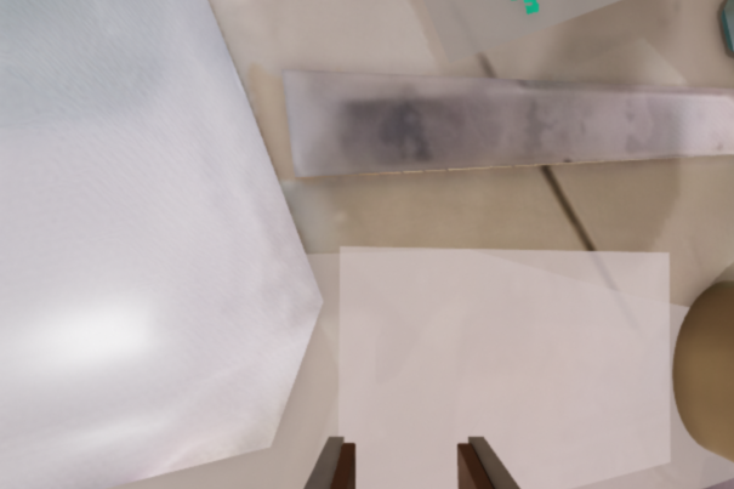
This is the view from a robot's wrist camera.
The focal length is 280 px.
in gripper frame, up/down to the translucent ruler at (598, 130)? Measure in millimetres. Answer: up 115
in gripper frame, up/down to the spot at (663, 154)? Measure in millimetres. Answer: up 109
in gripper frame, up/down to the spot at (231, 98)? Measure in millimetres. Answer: up 101
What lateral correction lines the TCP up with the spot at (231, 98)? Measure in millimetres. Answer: left 53
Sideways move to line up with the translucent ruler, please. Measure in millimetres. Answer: right 94
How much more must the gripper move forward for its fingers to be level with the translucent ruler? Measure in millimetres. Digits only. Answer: 55
